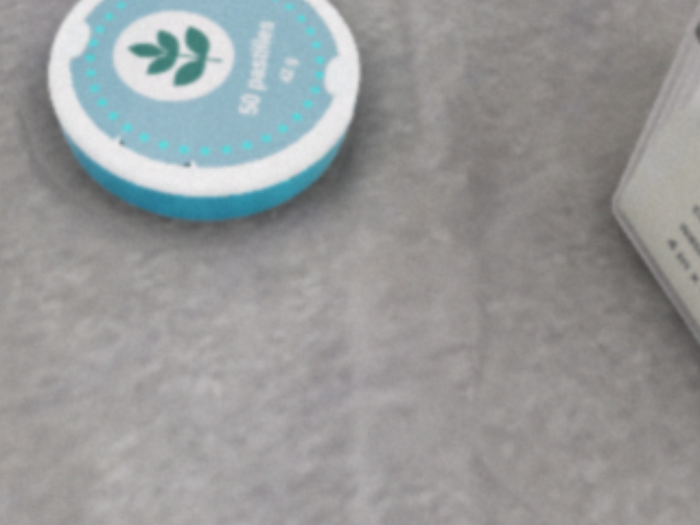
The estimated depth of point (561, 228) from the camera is 21 centimeters.
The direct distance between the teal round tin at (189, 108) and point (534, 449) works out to 11 centimeters.
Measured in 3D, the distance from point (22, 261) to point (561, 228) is 13 centimeters.
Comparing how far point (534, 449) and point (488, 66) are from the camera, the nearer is point (534, 449).
